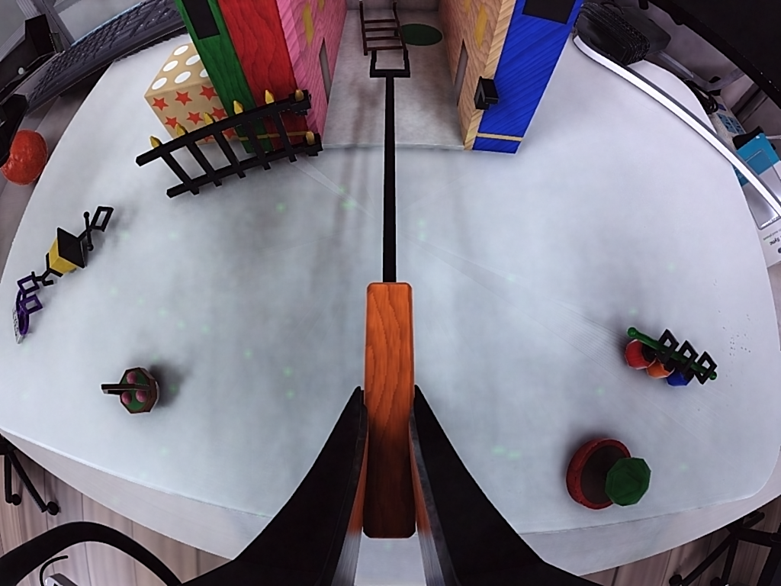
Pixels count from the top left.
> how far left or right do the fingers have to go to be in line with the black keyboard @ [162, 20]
left: 25 cm
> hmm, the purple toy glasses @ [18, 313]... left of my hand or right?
left
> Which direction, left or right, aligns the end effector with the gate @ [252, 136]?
left
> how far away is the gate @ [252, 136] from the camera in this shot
16 cm
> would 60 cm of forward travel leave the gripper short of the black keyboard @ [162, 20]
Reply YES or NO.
NO
